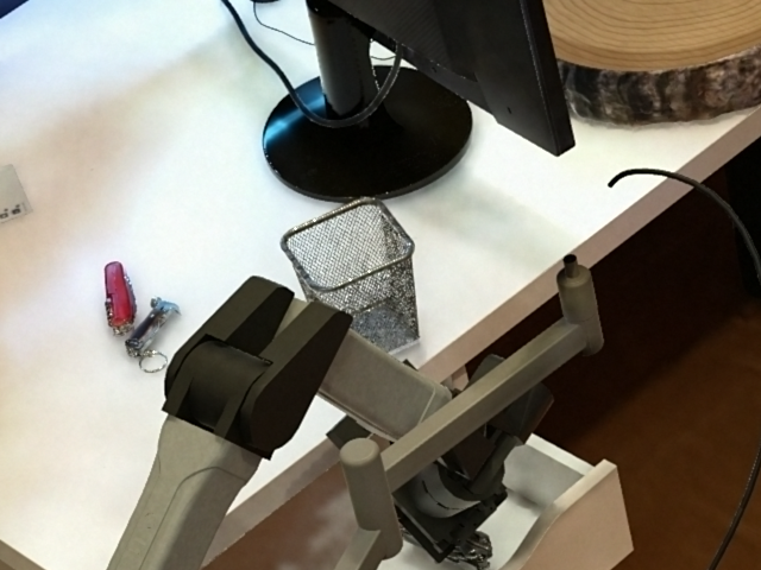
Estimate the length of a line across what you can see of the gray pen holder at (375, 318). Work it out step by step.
Physical size ≈ 13.5 cm
Edges: (333, 210), (397, 351)
Apparent size = √((397 − 333)² + (351 − 210)²) = 155 px
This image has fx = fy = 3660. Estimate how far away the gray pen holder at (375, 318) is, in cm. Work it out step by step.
Depth = focal length × physical size ÷ apparent size = 3660 × 13.5 ÷ 155 = 318.8 cm
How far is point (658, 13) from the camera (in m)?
3.421
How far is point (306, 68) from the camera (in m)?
3.542
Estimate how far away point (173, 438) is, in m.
2.722
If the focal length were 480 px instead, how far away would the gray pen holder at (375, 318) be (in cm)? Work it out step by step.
Depth = focal length × physical size ÷ apparent size = 480 × 13.5 ÷ 155 = 41.8 cm
